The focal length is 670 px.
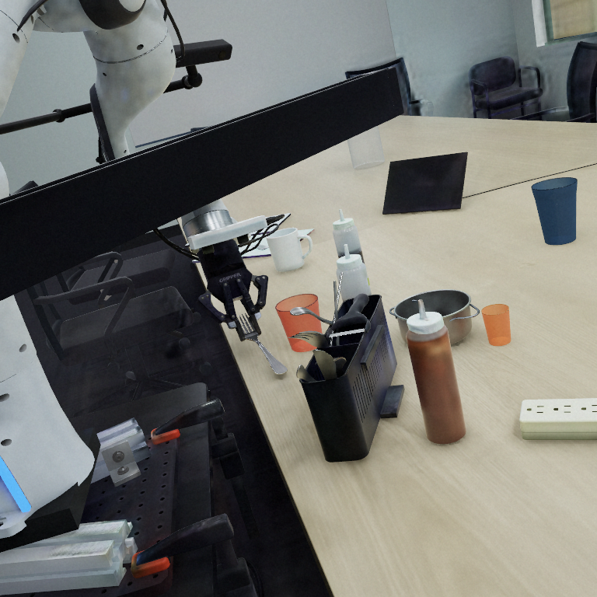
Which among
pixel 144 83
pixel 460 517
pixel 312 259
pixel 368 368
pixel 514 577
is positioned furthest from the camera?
pixel 312 259

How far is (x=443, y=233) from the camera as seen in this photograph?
1586mm

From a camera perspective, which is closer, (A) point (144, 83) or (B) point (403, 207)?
(A) point (144, 83)

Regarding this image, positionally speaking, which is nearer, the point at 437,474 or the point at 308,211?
the point at 437,474

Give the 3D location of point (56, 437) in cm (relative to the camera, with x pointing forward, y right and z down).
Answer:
(70.5, -25.6, 14.7)

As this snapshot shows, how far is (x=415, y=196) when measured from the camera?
1.84 meters

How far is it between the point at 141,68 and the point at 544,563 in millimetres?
765

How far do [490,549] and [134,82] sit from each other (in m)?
0.73

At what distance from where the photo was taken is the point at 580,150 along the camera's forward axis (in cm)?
206.9

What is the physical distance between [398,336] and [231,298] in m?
0.30

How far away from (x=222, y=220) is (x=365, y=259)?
0.47 metres

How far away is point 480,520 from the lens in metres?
0.65

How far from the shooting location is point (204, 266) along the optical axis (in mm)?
1174

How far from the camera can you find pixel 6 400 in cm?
66.3

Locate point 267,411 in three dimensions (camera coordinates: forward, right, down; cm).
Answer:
(96.7, -4.6, 16.4)

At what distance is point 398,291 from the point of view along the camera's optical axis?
4.259 ft

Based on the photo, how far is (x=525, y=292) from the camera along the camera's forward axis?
3.754ft
